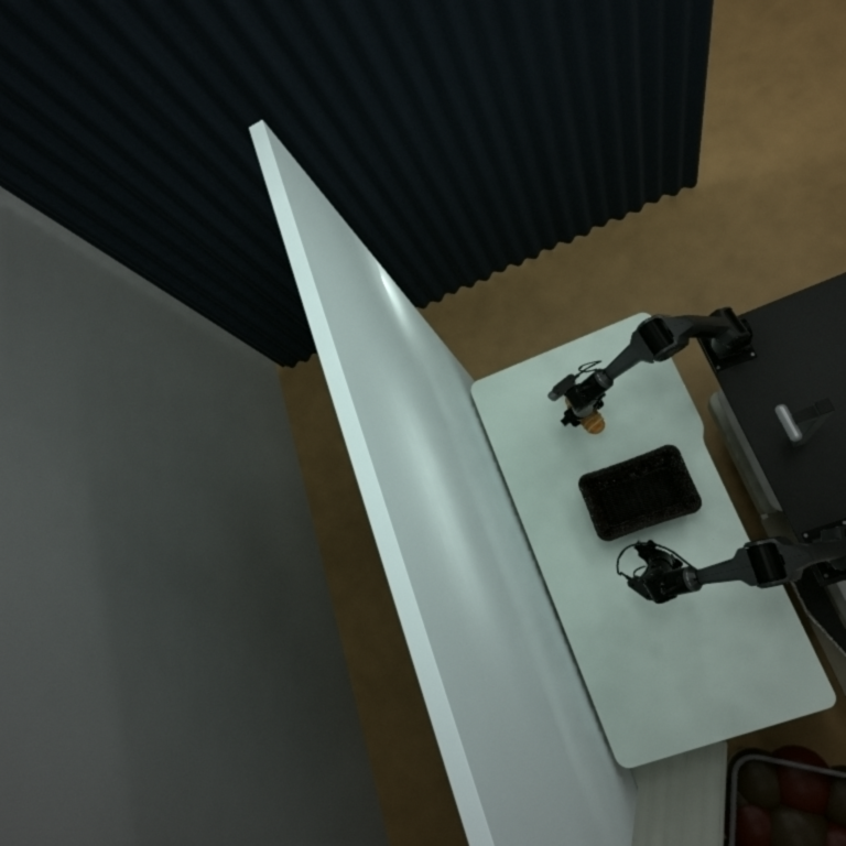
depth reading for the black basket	1.92 m.
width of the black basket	0.20 m.
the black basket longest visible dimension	0.29 m.
